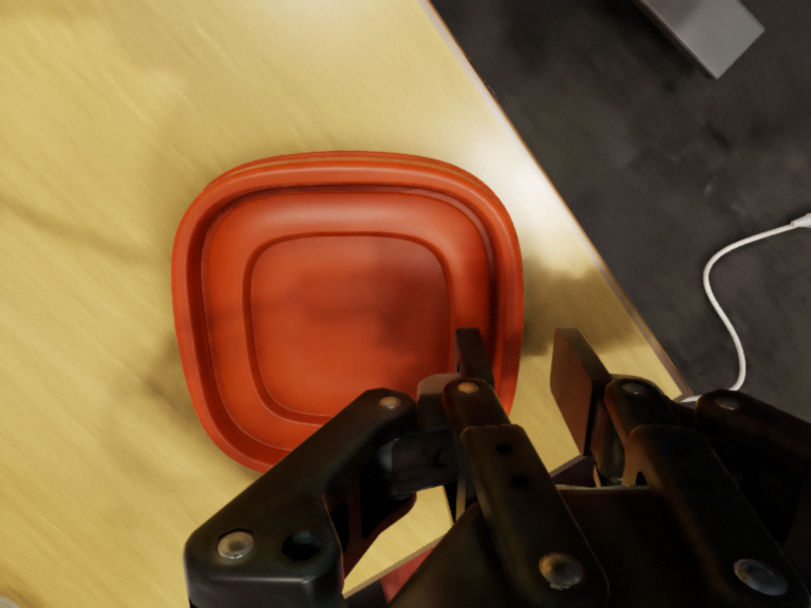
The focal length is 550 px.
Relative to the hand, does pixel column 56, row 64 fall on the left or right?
Left.
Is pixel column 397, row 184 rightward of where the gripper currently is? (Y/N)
N.
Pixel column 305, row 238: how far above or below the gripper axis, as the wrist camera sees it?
3.4 cm up.
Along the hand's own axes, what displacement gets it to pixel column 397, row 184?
3.6 cm left, then 5.2 cm up, then 0.6 cm forward.
